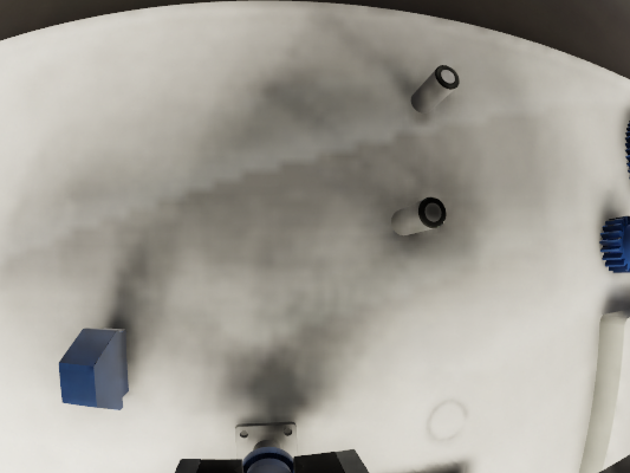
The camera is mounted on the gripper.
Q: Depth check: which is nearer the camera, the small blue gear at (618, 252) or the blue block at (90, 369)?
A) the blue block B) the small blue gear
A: A
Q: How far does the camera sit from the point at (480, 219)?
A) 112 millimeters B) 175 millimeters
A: A
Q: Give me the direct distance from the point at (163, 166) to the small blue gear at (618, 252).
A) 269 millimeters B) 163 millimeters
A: B
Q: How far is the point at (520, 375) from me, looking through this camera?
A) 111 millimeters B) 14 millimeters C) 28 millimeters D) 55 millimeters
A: A
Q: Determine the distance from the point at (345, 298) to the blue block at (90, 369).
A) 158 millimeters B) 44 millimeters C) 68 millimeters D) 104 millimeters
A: C
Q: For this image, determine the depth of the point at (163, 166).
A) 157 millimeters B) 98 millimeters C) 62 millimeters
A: B
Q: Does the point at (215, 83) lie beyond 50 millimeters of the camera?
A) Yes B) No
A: A
